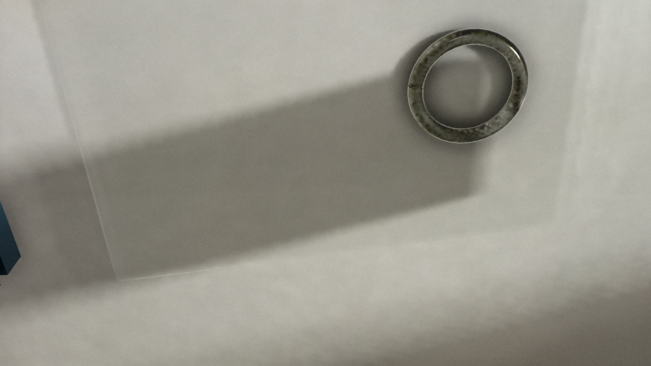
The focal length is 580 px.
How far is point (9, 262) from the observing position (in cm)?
7.6

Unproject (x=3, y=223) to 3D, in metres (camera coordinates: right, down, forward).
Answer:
(-0.041, 0.005, 0.075)

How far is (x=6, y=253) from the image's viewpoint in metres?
0.075

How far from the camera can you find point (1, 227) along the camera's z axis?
2.94 inches

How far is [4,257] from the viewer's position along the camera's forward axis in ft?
0.246

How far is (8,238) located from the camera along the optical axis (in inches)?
2.99

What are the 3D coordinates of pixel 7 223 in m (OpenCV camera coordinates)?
(-0.041, 0.005, 0.076)

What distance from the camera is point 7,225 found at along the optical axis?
7.6 centimetres

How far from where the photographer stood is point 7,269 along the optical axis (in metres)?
0.076

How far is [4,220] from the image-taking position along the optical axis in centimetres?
7.5

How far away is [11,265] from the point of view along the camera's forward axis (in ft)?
0.251

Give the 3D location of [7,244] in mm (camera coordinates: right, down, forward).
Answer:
(-41, 8, 76)
